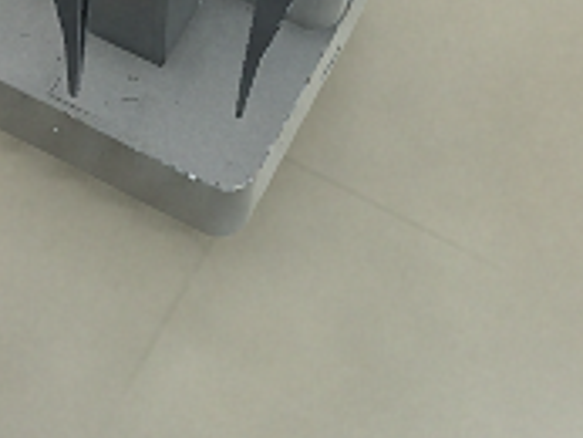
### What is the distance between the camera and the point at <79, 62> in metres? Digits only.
0.70

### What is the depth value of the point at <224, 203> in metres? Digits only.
1.78

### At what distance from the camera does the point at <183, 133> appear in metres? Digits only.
1.75

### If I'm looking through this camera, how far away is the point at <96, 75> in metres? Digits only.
1.77

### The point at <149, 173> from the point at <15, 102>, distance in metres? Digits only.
0.22

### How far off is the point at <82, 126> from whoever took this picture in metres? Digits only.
1.76

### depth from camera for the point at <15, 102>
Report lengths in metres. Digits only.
1.80

